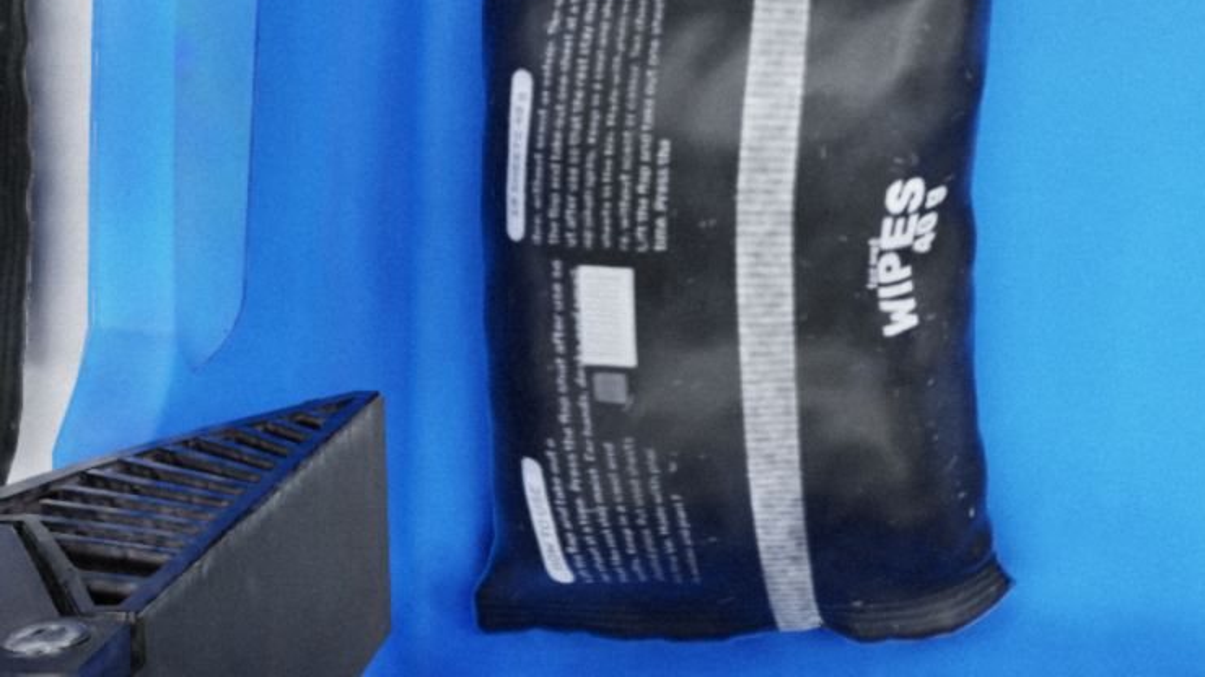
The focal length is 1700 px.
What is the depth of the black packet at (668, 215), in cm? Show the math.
True size ≈ 7.0 cm
Endpoints: (478, 214), (975, 219)
Size in the image = √((975 − 478)² + (219 − 214)²) = 497 px
Depth = focal length × true size / size in the image = 1700 × 7.0 / 497 = 23.9 cm
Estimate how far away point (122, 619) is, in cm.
11.5
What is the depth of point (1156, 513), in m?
0.28
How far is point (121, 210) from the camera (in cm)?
19.6
